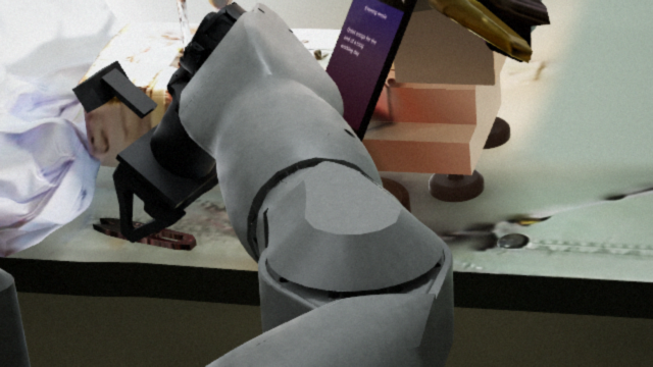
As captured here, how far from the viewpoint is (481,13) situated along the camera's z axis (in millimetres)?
1691

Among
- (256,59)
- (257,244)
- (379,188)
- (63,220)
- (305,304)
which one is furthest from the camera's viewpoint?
(63,220)

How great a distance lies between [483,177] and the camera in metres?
1.826

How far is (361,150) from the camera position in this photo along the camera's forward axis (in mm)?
1392

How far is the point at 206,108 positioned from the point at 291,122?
0.141 metres

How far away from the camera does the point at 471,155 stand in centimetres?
178.9

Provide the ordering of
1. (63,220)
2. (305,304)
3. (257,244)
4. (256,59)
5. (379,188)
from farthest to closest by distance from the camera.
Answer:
(63,220) → (256,59) → (257,244) → (379,188) → (305,304)

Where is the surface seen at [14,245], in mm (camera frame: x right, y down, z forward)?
(-268, 53, 1781)

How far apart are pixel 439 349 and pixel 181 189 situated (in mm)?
525

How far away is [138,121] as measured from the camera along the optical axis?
1852 mm

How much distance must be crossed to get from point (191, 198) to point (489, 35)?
0.282 meters

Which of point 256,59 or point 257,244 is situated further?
point 256,59

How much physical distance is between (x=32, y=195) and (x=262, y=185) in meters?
0.538

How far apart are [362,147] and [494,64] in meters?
0.405

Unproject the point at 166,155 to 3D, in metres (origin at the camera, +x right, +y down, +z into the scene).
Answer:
(-0.131, -0.023, 1.707)

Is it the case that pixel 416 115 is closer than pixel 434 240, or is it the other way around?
pixel 434 240

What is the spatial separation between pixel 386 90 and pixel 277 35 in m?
0.255

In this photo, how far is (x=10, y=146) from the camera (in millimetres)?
1905

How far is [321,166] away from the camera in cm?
131.1

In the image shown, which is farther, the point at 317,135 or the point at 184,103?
the point at 184,103

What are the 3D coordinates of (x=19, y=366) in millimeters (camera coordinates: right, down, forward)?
(-155, 92, 1047)

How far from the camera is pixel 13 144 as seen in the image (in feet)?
6.249

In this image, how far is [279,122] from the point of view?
1400 millimetres
